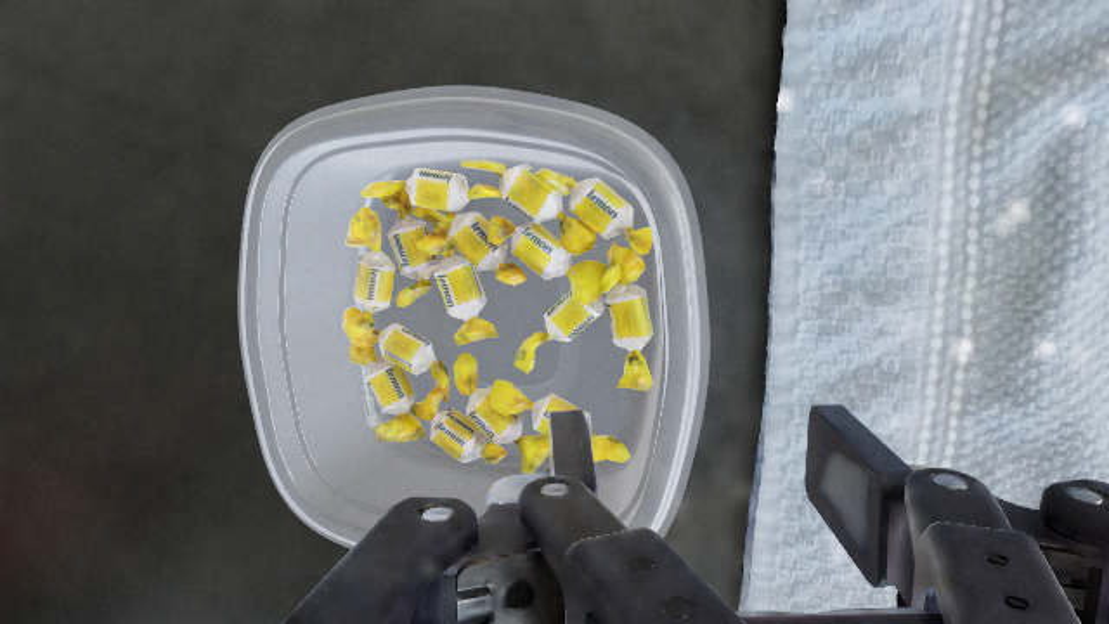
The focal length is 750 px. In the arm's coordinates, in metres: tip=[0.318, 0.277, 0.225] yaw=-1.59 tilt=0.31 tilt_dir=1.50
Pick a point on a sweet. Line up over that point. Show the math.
Sweet: pixel (555, 262)
Spot straight below the gripper: (728, 319)
Gap right in the image ≈ -0.064 m
Gap up in the image ≈ 0.022 m
Image right, in the arm's axes = (cos(yaw), sin(yaw)) = (cos(-1.59), sin(-1.59)) = (-0.019, -1.000)
Image up, in the arm's axes = (-sin(yaw), cos(yaw)) = (1.000, -0.019)
Move = gap right × image right + gap up × image up = -0.064 × (-0.019, -1.000) + 0.022 × (1.000, -0.019) = (0.023, 0.064) m
Target = tip + move = (0.318, 0.277) + (0.023, 0.064) = (0.341, 0.341) m
Distance to move = √(0.023² + 0.064²) = 0.068 m
Already lined up (within 0.02 m)? 0.068 ≥ 0.02, so no
